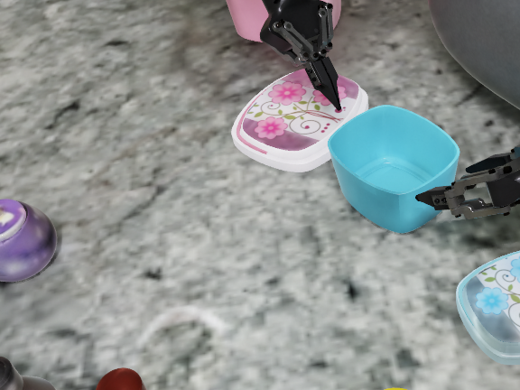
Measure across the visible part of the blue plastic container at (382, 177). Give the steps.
Physical size ≈ 13.0 cm
Edges: (364, 215), (415, 113)
Size in pixels = sqrt((415 - 364)^2 + (215 - 113)^2) = 114 px
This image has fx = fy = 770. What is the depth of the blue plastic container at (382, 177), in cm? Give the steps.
Distance = focal length * physical size / size in pixels = 770 * 13.0 / 114 = 87.8 cm
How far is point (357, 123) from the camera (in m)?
0.882
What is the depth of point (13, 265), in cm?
84.3
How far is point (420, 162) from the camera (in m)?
0.903
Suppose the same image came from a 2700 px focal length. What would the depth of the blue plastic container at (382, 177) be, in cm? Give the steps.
Distance = focal length * physical size / size in pixels = 2700 * 13.0 / 114 = 307.9 cm
